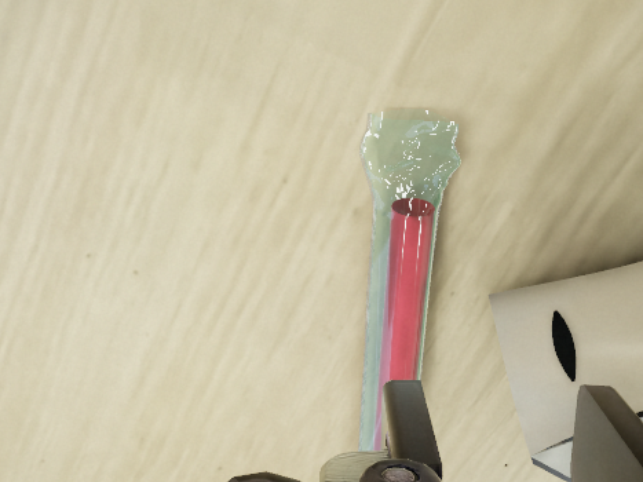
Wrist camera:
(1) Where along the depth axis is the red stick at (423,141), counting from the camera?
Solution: 21.2 cm
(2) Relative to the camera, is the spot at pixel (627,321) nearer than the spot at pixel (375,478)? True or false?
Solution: false
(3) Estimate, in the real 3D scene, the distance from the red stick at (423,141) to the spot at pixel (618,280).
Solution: 7.0 cm
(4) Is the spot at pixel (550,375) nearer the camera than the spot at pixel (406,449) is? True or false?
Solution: false
